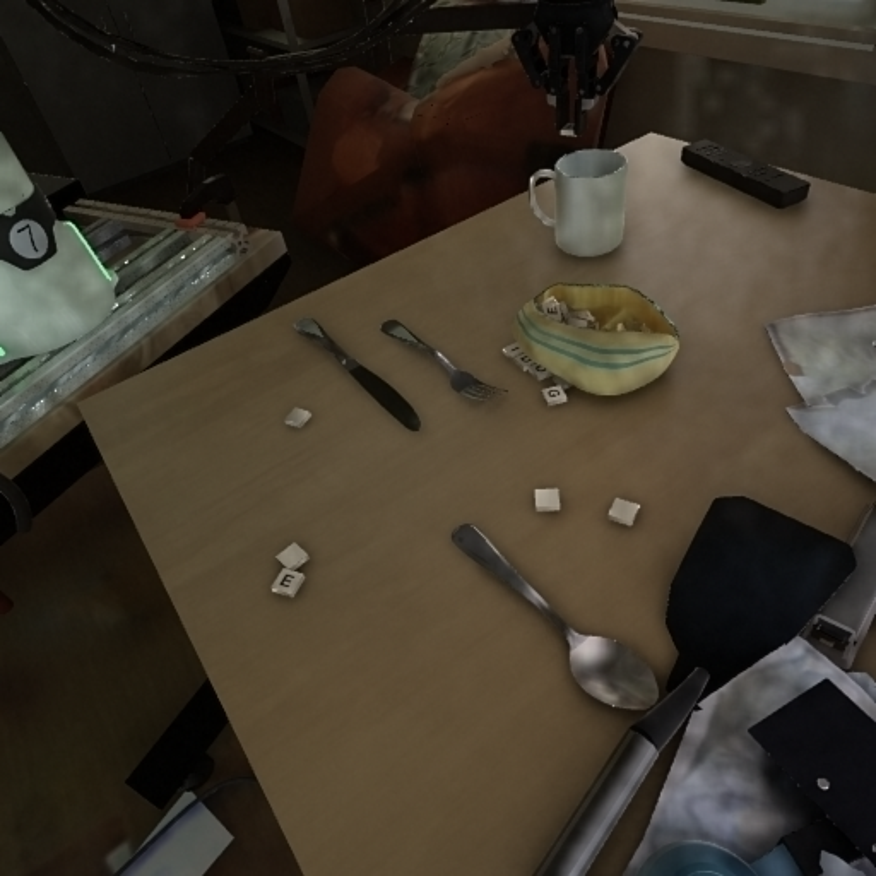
Input: Identify whichever of the black spatula @ 774,587 and the white mug lies farther from the camera.
Output: the white mug
Input: closer to camera: the spoon or the black remote control?
Output: the spoon
Input: Measure the width of the white mug from the image.
Output: 114 mm
